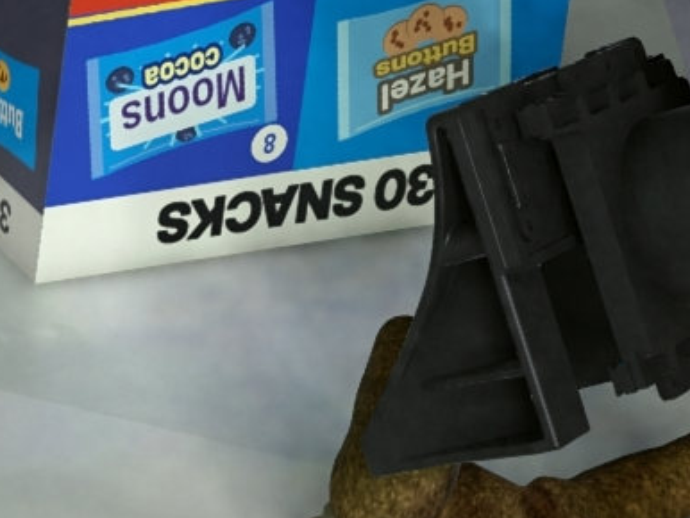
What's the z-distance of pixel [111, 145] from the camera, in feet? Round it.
4 ft

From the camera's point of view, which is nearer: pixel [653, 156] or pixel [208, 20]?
pixel [653, 156]

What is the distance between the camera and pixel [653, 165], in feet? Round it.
3 ft

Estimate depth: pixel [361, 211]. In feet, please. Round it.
5 ft

